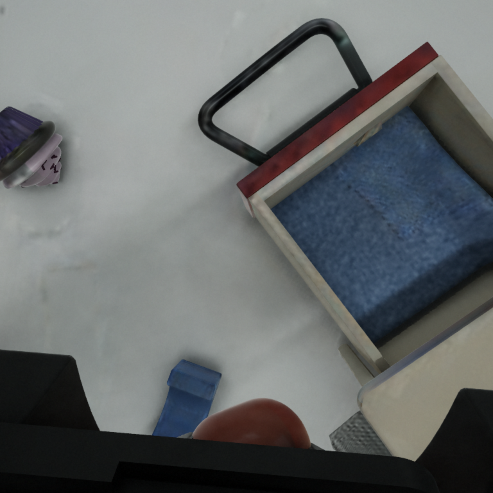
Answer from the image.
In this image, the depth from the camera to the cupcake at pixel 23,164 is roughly 27.0 cm.
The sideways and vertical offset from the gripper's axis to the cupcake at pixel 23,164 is 14.7 cm left and 6.1 cm up.
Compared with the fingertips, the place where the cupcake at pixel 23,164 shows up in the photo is higher.
